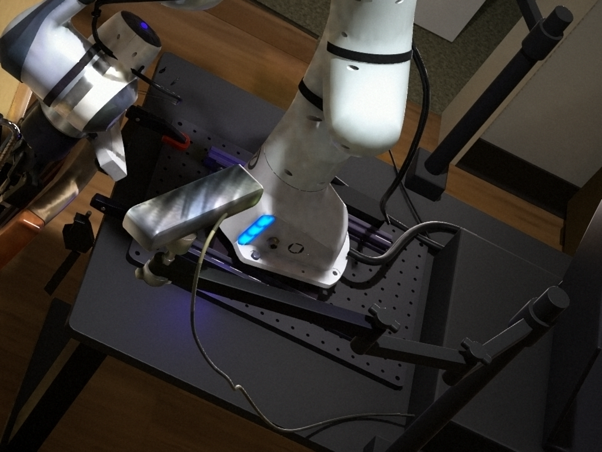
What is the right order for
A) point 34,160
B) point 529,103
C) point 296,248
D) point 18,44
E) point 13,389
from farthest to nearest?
point 529,103 → point 13,389 → point 296,248 → point 34,160 → point 18,44

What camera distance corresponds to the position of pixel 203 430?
11.492 ft

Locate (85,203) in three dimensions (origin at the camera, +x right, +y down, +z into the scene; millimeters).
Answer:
(-437, -45, 3698)

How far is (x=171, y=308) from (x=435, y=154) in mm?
585

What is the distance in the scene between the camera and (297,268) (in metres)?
2.664

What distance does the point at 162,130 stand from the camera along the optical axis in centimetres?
275.8

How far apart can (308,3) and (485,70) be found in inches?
18.85

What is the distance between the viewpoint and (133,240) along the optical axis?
2621 mm

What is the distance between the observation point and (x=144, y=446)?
3.415m

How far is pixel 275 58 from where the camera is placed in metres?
4.230

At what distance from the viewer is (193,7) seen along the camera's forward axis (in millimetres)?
2213

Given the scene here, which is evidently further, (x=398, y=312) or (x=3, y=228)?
(x=398, y=312)

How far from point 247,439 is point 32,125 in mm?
1249

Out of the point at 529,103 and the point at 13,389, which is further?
the point at 529,103

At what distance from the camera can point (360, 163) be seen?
9.721 feet

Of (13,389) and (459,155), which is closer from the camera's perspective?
(13,389)

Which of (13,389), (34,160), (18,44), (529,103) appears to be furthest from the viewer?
(529,103)

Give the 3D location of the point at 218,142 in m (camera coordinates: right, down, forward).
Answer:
(-0.128, -0.129, 2.819)

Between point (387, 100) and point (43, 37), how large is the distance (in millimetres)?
451

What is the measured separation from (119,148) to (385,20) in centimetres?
42.7

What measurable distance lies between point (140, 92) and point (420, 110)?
754 mm

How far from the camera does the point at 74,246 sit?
2679 millimetres

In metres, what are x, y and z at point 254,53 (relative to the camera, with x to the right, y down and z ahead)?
(-0.108, -0.398, 4.206)
